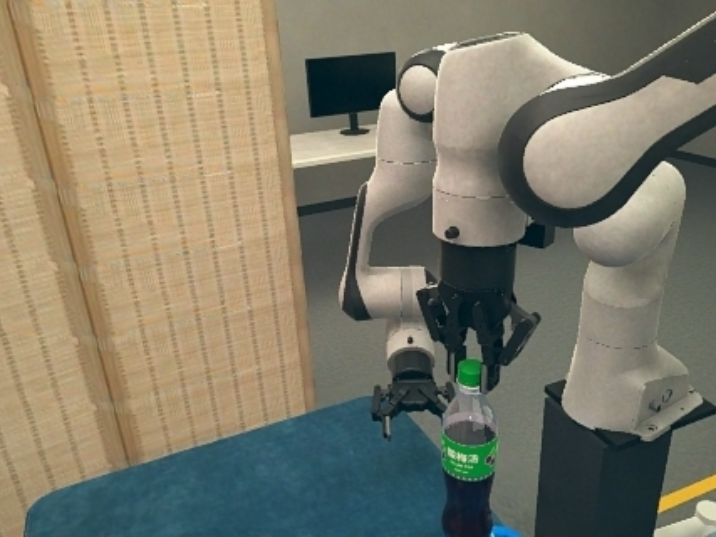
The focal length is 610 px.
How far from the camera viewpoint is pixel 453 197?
54.0 cm

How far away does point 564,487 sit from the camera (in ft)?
3.320

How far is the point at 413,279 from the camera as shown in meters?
1.100

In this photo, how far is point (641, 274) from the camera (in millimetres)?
854

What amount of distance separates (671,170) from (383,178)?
1.424ft

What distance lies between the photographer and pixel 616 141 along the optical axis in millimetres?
395

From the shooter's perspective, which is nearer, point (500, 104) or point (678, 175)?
point (500, 104)

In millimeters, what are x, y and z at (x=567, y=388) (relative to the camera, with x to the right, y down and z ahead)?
(338, 193, 974)

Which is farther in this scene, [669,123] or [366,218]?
[366,218]

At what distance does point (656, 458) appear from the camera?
955mm

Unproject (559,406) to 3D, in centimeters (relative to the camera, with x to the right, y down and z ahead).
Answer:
(33.0, 22.6, 99.0)

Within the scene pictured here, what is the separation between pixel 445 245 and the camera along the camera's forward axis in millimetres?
576

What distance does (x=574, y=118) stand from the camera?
40.0 centimetres

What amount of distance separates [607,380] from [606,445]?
0.098 meters

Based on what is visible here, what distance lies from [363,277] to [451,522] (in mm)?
489

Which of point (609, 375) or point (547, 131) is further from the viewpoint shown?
point (609, 375)

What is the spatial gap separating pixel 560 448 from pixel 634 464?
0.114 meters
